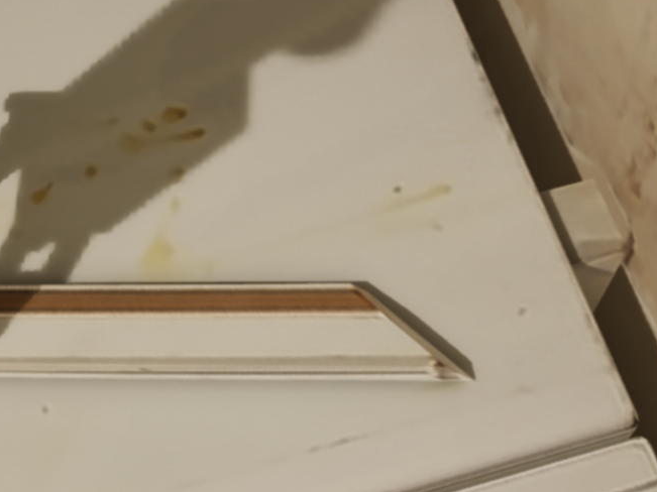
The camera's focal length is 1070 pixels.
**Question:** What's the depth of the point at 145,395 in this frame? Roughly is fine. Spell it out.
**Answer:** Fifty-seven centimetres.

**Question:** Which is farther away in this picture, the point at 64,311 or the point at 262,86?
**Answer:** The point at 262,86.

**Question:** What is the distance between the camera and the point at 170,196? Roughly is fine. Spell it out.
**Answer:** Sixty-three centimetres.

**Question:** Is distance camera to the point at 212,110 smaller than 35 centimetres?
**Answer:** No.

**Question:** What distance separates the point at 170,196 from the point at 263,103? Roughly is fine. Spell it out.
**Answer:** Eight centimetres.

